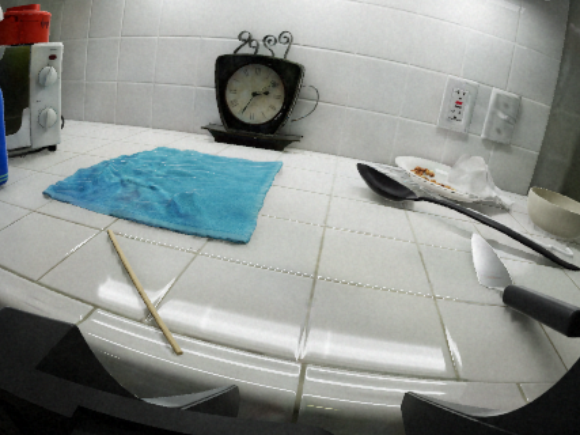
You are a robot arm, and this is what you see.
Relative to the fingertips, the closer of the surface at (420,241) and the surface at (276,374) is the surface at (276,374).
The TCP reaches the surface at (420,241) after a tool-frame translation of 0.12 meters to the right, 0.05 meters down and 0.27 meters forward.
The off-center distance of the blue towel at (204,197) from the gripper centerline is 0.15 meters to the left.
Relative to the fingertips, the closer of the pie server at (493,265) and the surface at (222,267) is the surface at (222,267).
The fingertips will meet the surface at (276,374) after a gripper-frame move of 0.03 meters to the left, 0.04 meters down and 0.05 meters forward.
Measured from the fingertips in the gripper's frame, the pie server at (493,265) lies 0.19 meters to the right, 0.06 meters down and 0.22 meters forward.
